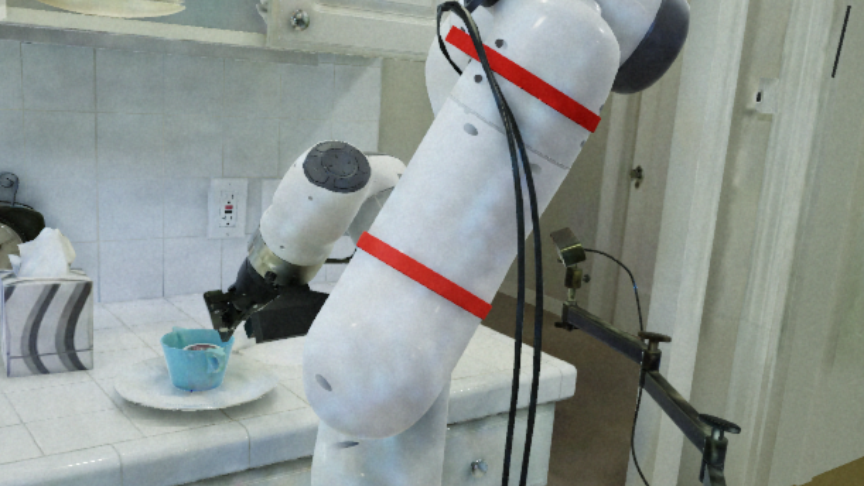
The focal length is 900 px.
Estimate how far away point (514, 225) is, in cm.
67.2
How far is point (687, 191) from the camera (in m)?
2.600
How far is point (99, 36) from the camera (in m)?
1.418
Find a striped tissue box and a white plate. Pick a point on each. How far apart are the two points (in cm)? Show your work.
Striped tissue box: pixel (54, 308), depth ≈ 124.0 cm
White plate: pixel (258, 376), depth ≈ 127.2 cm
Offset in the image plane ≈ 29.0 cm
Depth offset = 127.2 - 124.0 = 3.2 cm
Total distance = √(offset in the image plane² + depth offset²) = √(29.0² + 3.2²) = 29.2 cm
